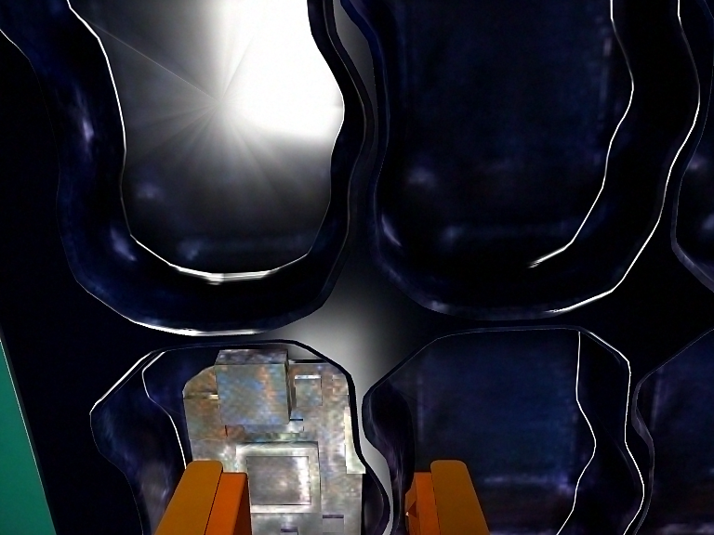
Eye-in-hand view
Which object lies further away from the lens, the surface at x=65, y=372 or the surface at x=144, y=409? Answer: the surface at x=144, y=409
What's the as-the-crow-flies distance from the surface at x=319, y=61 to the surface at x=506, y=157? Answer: ~3.9 cm
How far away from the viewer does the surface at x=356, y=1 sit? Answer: ~11.3 cm
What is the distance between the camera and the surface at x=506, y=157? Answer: ~13.3 cm
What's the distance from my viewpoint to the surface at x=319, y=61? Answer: ~12.5 cm
